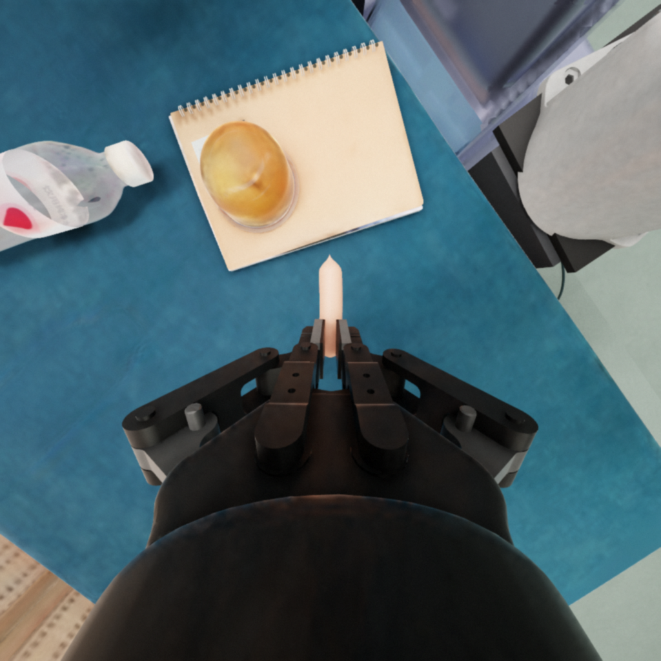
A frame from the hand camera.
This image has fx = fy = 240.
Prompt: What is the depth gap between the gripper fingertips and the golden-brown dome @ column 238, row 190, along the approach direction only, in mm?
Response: 85 millimetres

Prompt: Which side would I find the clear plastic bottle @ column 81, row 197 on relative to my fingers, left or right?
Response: left

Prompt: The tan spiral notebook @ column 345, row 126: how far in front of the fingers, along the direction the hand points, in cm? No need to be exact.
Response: 15 centimetres

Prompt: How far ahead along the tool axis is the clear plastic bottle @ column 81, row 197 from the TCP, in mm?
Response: 92 millimetres

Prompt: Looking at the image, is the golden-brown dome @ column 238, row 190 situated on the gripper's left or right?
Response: left

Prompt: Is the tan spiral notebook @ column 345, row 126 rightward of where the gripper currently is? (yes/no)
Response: yes

